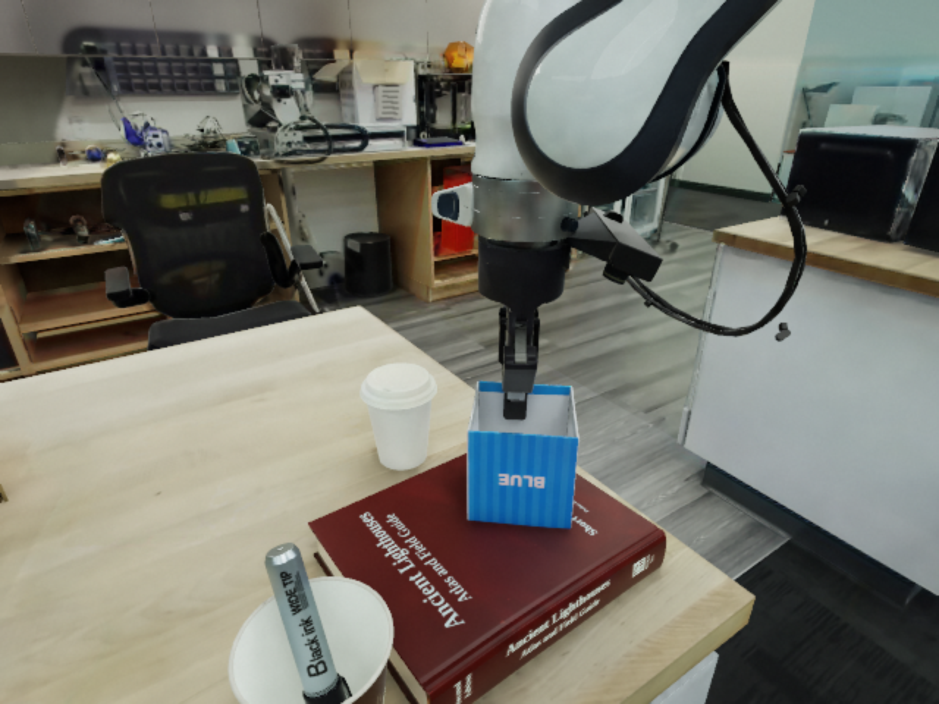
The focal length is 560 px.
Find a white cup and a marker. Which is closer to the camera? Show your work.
White cup: at (398, 439), depth ≈ 60.2 cm
Marker: at (308, 637), depth ≈ 33.1 cm
Compare the depths: 33.1 < 60.2
Answer: marker
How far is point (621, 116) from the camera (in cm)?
28.2
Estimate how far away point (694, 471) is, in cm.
202.3
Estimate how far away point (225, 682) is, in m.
0.405
